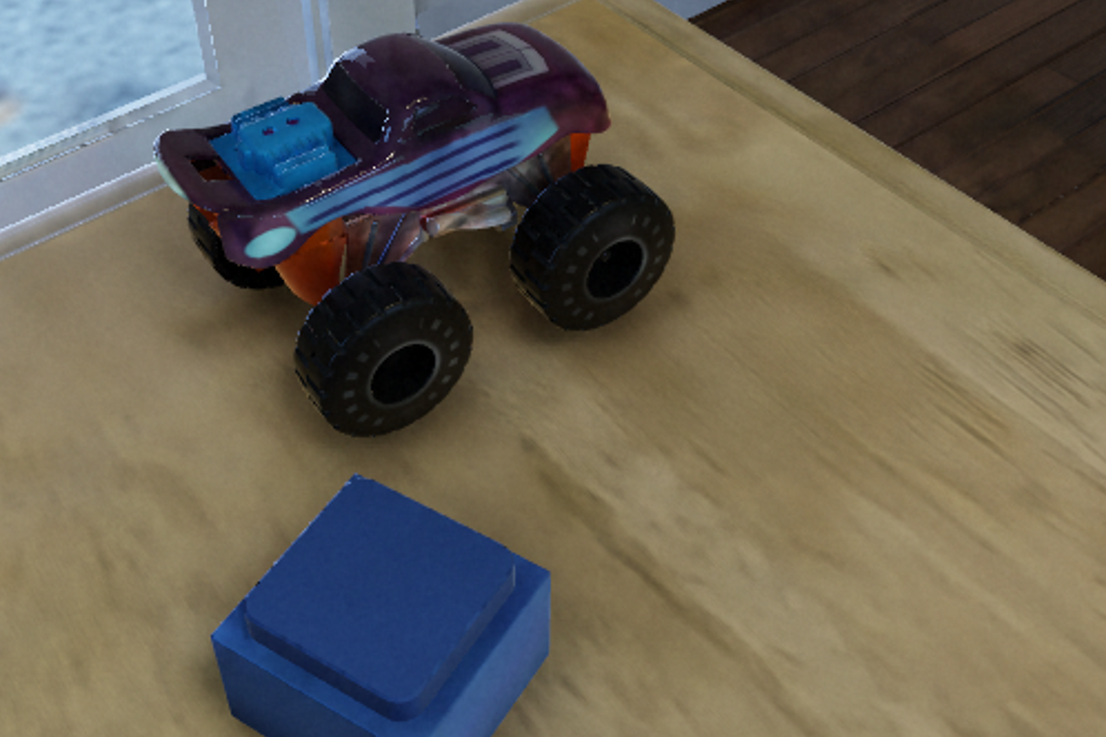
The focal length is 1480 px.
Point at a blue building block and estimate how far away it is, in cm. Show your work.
Pixel: (363, 653)
Opposite edges: (270, 568), (505, 715)
Apparent span = sqrt((505 - 270)^2 + (715 - 568)^2) = 277 px
Physical span ≈ 3.7 cm
Distance = focal length * physical span / apparent span = 1480 * 3.7 / 277 = 19.8 cm
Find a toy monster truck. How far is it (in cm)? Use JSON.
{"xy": [494, 112], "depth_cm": 22.7}
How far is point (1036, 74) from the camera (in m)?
1.818
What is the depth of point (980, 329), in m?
0.247
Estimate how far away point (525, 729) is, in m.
0.198
